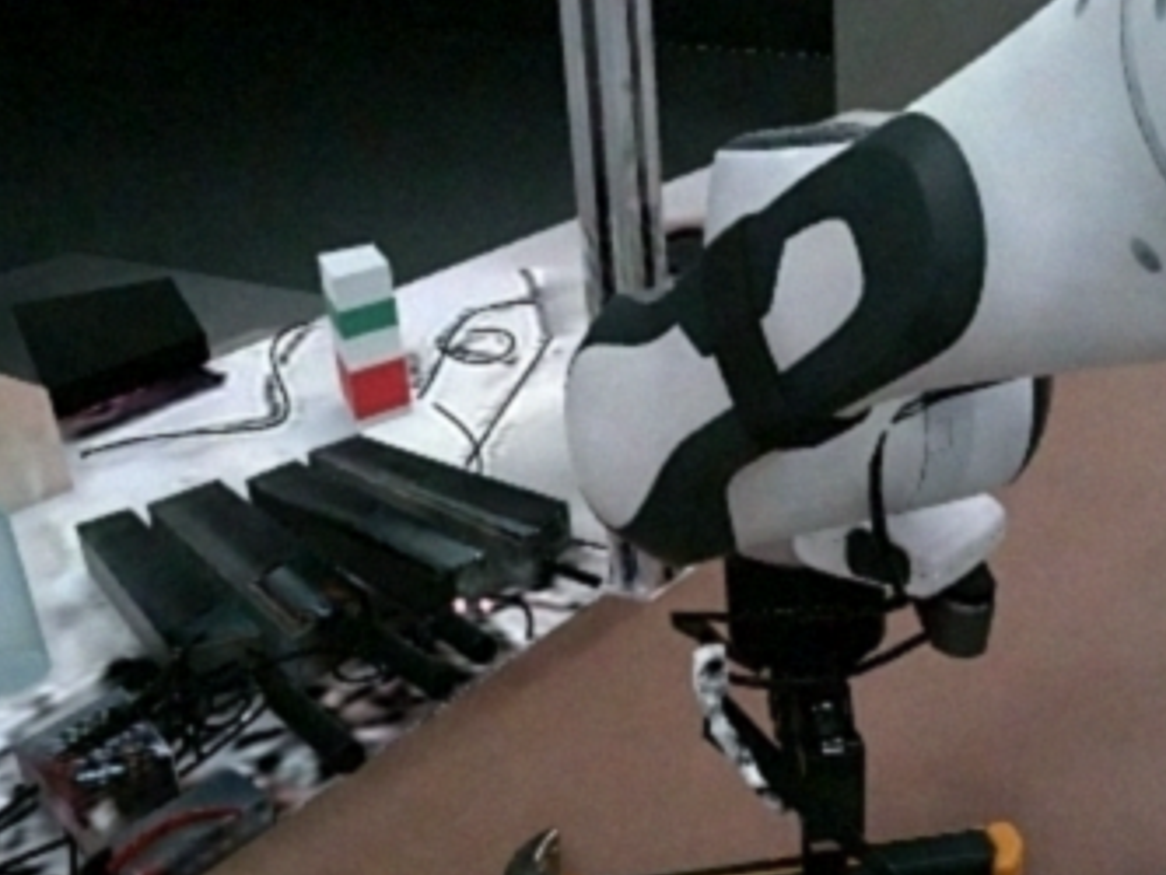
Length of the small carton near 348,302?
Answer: Somewhere around 0.15 meters.
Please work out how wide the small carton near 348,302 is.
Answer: About 0.06 meters, judging by the image.
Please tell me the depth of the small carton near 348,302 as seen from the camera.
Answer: About 1.38 meters from the camera.
